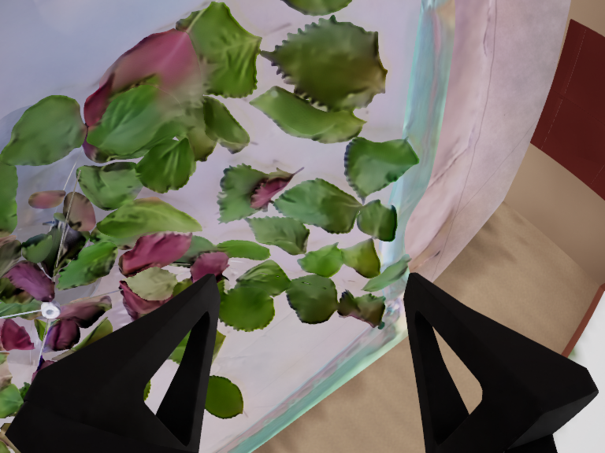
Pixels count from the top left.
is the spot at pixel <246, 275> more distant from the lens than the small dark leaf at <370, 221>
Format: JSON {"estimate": true}
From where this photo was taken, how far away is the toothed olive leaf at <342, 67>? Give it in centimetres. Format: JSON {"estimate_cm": 18.7}
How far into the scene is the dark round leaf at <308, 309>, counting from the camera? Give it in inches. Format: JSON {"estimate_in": 16.9}
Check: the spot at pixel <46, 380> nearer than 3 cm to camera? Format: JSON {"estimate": false}
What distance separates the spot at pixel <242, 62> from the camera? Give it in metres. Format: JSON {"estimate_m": 0.188}
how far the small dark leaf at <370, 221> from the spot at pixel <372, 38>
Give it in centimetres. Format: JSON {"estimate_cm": 19.2}
